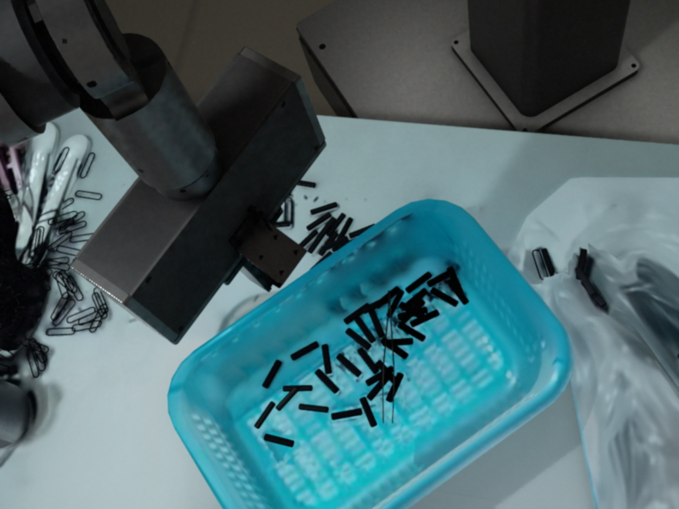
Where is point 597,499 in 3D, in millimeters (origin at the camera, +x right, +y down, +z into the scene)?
(197, 188, 680)

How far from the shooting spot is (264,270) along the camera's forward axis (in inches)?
21.88

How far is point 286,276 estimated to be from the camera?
1.829 feet

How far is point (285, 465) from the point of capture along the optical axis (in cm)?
74.1

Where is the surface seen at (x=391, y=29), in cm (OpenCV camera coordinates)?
(7.5, -32.5, 128.1)

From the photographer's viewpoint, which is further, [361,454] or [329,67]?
[329,67]

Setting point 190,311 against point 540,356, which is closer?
point 190,311

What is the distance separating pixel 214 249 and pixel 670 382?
34.9 cm

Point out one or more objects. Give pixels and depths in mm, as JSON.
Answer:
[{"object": "blue plastic basket", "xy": [479, 381], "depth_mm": 738}]

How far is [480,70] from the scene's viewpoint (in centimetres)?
121.7

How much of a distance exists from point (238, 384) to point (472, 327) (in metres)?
0.208

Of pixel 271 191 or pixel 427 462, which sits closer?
pixel 271 191

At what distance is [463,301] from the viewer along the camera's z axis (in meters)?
0.762

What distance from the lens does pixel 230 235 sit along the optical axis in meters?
0.539

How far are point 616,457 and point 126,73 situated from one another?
46.2 centimetres

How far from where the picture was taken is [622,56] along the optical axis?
46.72 inches

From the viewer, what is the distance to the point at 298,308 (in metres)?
0.744

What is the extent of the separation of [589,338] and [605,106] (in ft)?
1.920
